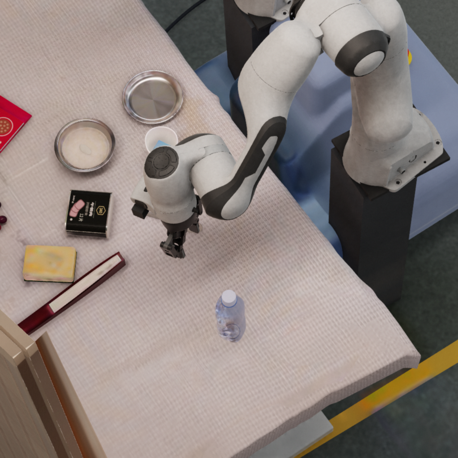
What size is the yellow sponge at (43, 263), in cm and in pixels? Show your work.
Physical size ≈ 11.0 cm
Edges: (24, 262), (75, 265)
Size in pixels = sqrt((75 - 24)^2 + (265 - 262)^2) = 51 px
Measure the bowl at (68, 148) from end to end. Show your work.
Physical size ≈ 13.5 cm
Edges: (54, 144), (115, 144)
Size in pixels = 115 - 54 = 61 px
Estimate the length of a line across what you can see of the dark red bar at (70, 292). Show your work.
Physical size ≈ 3.8 cm
Edges: (67, 287), (77, 301)
Size in pixels = sqrt((77 - 67)^2 + (301 - 287)^2) = 17 px
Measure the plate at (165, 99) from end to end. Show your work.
Physical size ≈ 13.8 cm
Edges: (122, 97), (183, 97)
Size in pixels = 183 - 122 = 61 px
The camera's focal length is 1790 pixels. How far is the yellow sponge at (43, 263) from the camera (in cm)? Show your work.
Depth = focal length * physical size / size in pixels = 1790 * 11.0 / 51 = 386.1 cm
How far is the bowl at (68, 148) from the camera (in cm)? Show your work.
Depth = focal length * physical size / size in pixels = 1790 * 13.5 / 61 = 396.1 cm
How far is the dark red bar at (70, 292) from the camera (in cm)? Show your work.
Depth = focal length * physical size / size in pixels = 1790 * 3.8 / 17 = 400.1 cm
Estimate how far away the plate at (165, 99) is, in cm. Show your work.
Depth = focal length * physical size / size in pixels = 1790 * 13.8 / 61 = 405.0 cm
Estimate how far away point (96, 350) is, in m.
3.804
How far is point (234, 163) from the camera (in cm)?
349.3
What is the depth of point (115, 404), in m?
3.752
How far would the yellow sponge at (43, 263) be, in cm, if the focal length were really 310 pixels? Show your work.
Depth = focal length * physical size / size in pixels = 310 * 11.0 / 51 = 66.9 cm
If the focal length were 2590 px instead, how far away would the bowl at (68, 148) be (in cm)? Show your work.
Depth = focal length * physical size / size in pixels = 2590 * 13.5 / 61 = 573.2 cm
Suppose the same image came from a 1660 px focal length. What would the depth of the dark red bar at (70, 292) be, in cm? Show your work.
Depth = focal length * physical size / size in pixels = 1660 * 3.8 / 17 = 371.1 cm
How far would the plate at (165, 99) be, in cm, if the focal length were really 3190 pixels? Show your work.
Depth = focal length * physical size / size in pixels = 3190 * 13.8 / 61 = 721.7 cm
